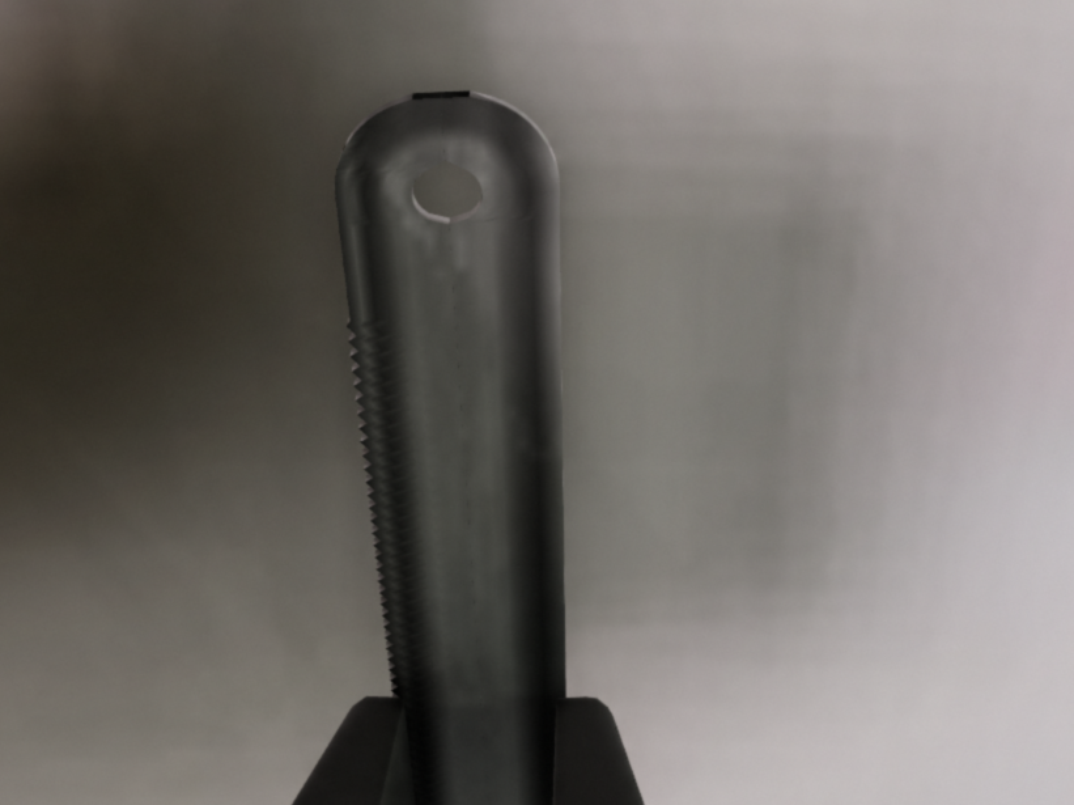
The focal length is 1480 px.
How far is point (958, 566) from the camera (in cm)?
15.4
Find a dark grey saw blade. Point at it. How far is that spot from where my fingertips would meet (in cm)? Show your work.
Where the fingertips would meet: pixel (484, 753), depth ≈ 10.3 cm
Dark grey saw blade: pixel (450, 323), depth ≈ 8.0 cm
Forward = object depth − fingertip depth = 8.0 − 10.3 = -2.3 cm
Right of the fingertips ≈ 0.0 cm
Down from the fingertips ≈ -3.0 cm
Total distance = √(forward² + right² + down²) = √((-2.3)² + 0.0² + (-3.0)²) = 3.8 cm
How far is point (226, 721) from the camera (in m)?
0.169
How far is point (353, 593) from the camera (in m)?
0.156
